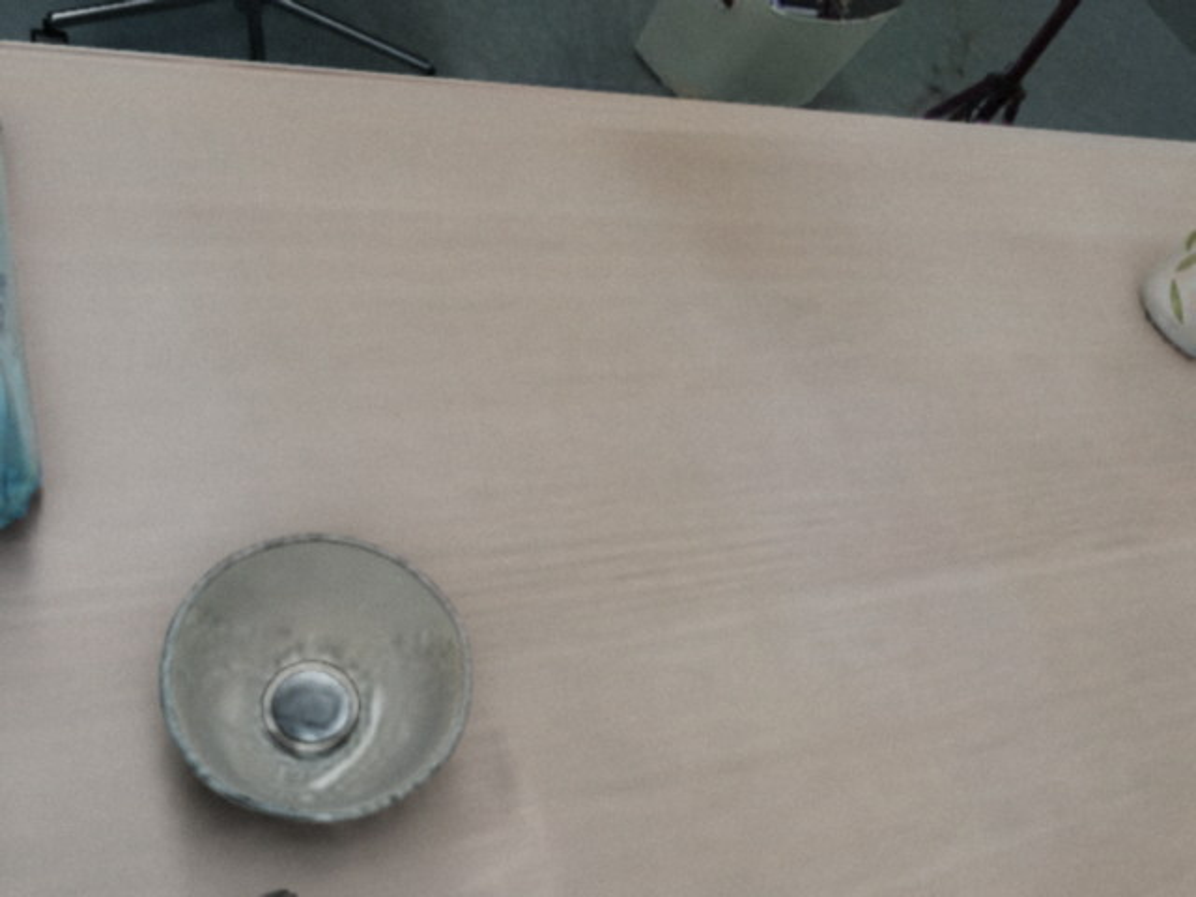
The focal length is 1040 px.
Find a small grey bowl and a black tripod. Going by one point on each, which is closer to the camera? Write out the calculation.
Small grey bowl: pixel (290, 656), depth ≈ 27.2 cm
Black tripod: pixel (1002, 85), depth ≈ 180.6 cm
Depths: 27.2 < 180.6
Answer: small grey bowl
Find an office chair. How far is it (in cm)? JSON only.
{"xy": [255, 38], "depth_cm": 142.9}
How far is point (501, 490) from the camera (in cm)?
33.7
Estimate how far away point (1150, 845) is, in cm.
34.5
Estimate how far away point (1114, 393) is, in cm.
48.4
